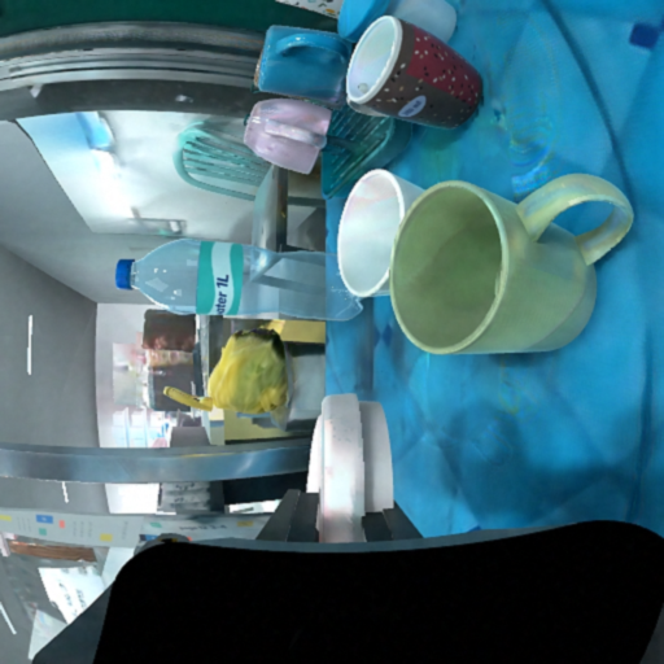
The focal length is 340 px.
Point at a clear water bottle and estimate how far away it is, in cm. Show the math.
Pixel: (254, 282)
Endpoints: (247, 315), (249, 245)
Apparent size = sqrt((249 - 247)^2 + (315 - 245)^2) = 70 px
Physical size: about 7.1 cm
Distance = focal length * physical size / apparent size = 340 * 7.1 / 70 = 34.5 cm
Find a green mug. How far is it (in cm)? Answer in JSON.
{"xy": [498, 300], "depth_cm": 11.6}
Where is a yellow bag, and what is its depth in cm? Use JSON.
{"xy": [254, 374], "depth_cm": 58.6}
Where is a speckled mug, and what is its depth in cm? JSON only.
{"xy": [435, 92], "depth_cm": 20.1}
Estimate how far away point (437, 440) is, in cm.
27.6
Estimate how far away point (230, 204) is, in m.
1.817
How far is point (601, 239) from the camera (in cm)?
13.7
